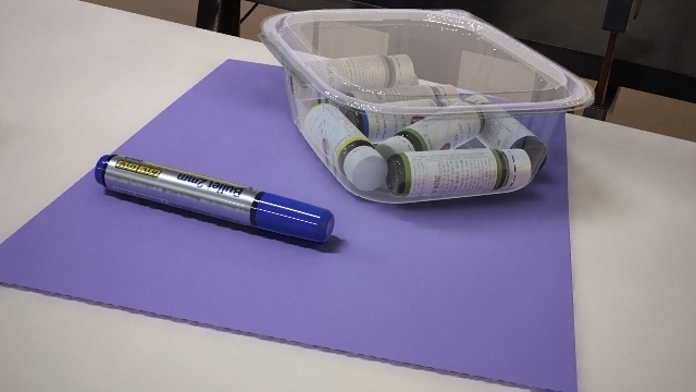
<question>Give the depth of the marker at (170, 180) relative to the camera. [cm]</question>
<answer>approximately 41.5 centimeters</answer>
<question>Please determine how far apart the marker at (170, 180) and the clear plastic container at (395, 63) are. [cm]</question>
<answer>approximately 13.6 centimeters</answer>
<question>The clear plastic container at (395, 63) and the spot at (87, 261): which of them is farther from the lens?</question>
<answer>the clear plastic container at (395, 63)</answer>
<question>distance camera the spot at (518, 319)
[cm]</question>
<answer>approximately 36.0 centimeters</answer>
